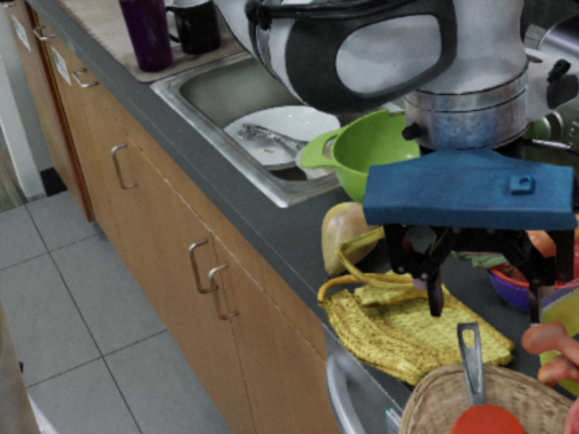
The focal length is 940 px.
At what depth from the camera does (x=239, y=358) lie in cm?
167.7

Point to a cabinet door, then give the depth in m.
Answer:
(178,236), 1.783 m

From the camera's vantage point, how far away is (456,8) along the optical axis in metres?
0.589

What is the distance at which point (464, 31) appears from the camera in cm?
59.8

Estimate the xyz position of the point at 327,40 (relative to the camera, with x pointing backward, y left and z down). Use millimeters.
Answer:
(-559, -23, -105)

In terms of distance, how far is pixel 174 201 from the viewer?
67.23 inches

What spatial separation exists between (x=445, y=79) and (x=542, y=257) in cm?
19.3

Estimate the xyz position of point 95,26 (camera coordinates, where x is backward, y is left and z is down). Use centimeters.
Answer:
(-201.8, 42.2, -41.7)

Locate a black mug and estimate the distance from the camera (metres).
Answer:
(195, 12), 1.723 metres

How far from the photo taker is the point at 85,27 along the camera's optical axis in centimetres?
202.1

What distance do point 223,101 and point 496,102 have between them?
3.719 feet

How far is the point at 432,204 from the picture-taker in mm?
612

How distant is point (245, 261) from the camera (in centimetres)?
140.8

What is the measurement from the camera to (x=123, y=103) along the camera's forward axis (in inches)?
67.23
